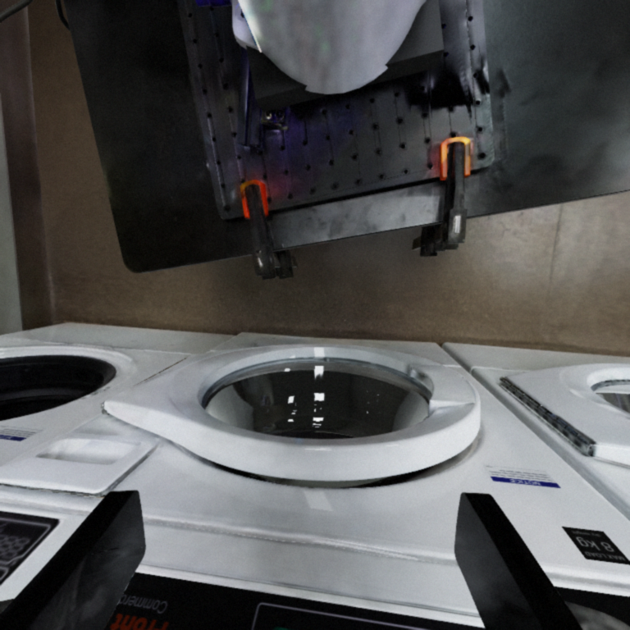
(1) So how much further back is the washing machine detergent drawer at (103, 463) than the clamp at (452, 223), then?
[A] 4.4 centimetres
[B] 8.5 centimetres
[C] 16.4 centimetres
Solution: B
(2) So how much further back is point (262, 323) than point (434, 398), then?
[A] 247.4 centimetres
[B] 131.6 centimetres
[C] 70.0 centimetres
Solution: C
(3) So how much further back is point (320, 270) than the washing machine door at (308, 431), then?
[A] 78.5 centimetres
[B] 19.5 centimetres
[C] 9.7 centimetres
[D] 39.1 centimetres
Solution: D
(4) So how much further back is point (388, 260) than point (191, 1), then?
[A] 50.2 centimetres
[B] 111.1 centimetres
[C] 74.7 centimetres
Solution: C
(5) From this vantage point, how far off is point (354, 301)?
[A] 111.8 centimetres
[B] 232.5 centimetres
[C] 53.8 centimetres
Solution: A
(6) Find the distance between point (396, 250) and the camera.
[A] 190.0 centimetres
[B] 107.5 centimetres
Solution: B
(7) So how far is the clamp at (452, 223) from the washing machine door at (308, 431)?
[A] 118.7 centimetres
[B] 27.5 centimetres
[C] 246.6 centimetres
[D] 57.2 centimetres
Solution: D
